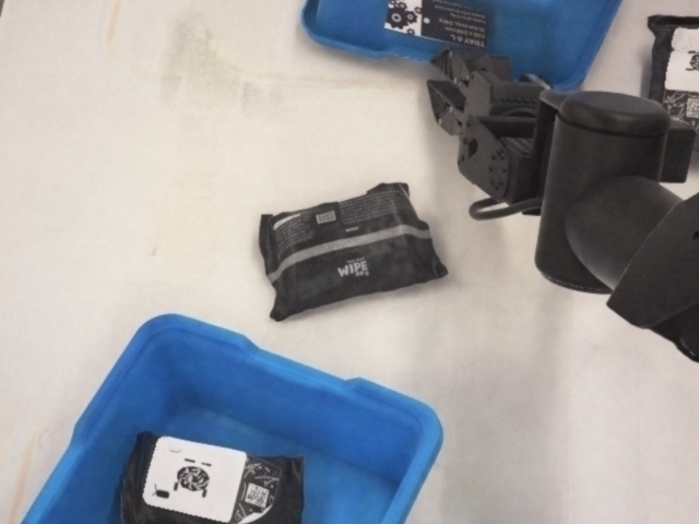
- point (97, 263) depth from viewpoint (meters): 2.1
- estimated depth of point (293, 10) (meters): 2.2
- the black packet at (371, 227) camera range (meters): 2.0
- point (194, 248) observed depth (meters): 2.1
- distance from point (612, 409) to the black packet at (371, 227) (meters): 0.2
